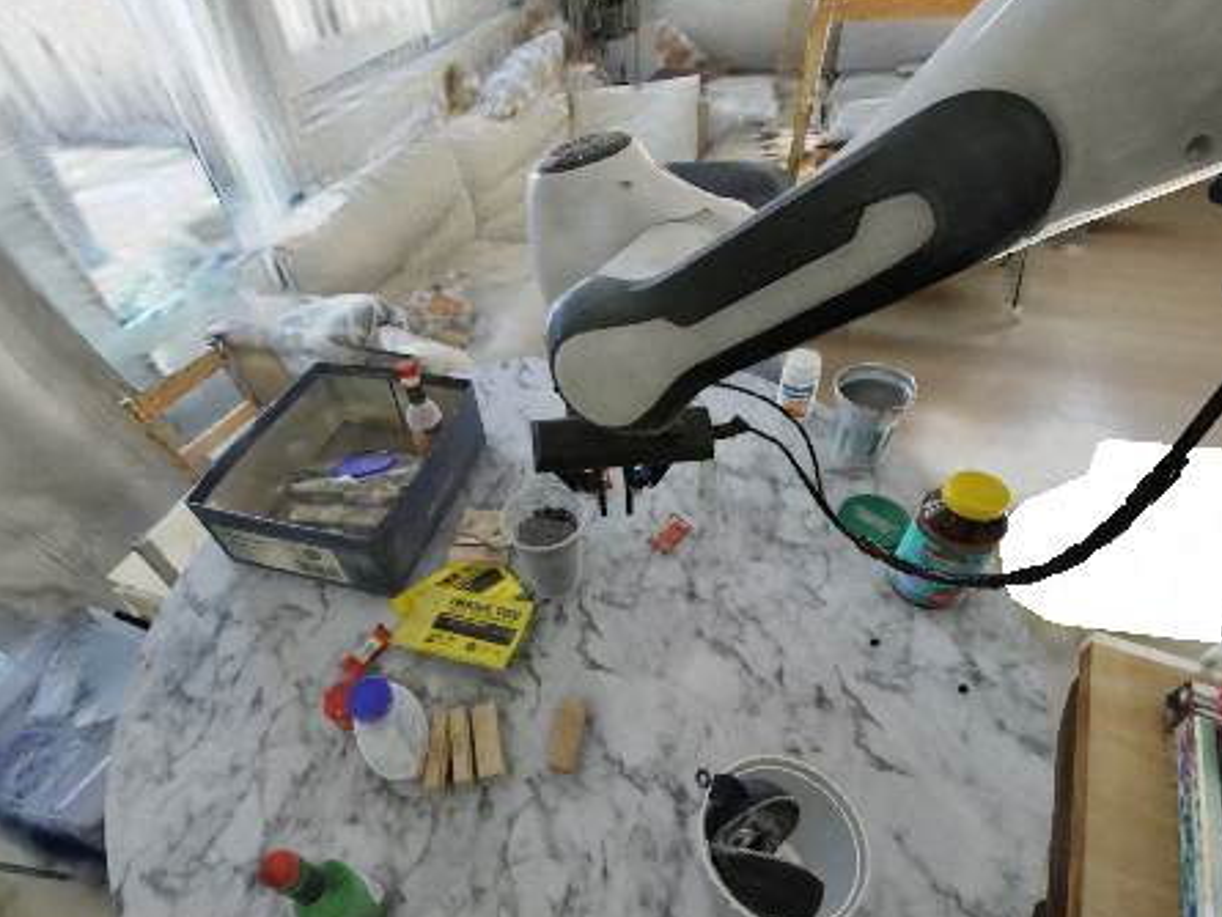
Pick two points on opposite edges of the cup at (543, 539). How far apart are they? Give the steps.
Real span ≈ 13.6 cm
Endpoints: (543, 483), (543, 595)
Apparent span = 595 - 483 = 112 px
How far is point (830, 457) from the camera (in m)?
0.866
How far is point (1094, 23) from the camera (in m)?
0.199
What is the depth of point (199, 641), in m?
0.779
